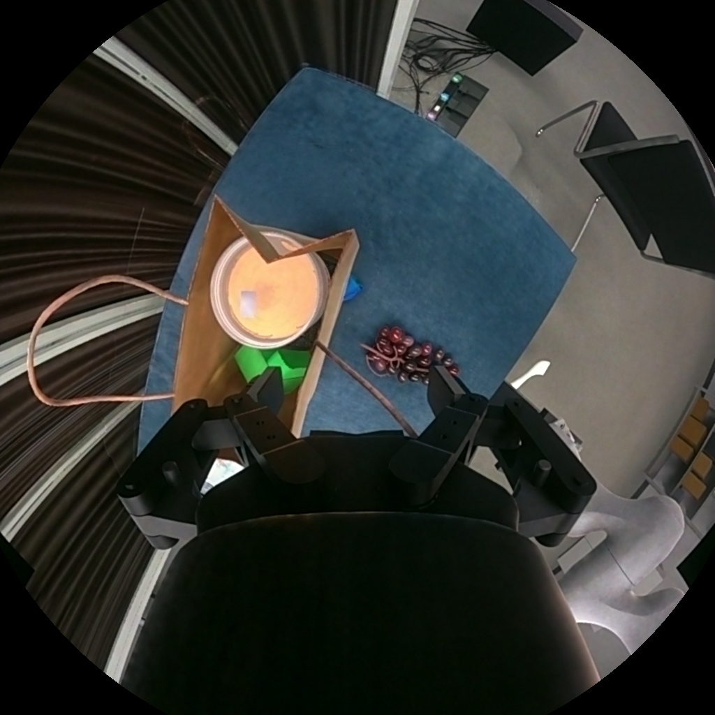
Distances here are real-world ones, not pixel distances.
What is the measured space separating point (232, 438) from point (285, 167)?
1.306 feet

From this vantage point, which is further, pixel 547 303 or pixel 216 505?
pixel 547 303

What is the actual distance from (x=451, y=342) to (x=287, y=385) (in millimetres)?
273

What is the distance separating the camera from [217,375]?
28.5 centimetres

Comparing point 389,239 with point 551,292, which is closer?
point 389,239

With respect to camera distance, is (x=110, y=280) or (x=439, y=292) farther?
(x=439, y=292)

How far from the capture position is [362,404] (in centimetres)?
47.3

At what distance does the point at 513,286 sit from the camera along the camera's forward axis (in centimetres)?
40.9

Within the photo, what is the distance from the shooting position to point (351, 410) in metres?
0.477

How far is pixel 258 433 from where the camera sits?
75mm

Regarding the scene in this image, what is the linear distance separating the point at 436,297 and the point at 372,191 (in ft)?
0.618

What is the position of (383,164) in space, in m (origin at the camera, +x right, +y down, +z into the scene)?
(0.039, -0.285, 0.343)

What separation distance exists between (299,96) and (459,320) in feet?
1.489

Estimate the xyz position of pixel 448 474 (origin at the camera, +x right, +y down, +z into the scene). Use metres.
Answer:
(0.024, 0.031, 0.068)

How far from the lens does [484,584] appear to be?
19 mm

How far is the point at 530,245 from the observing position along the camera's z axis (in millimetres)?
384

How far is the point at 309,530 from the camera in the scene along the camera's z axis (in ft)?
0.084
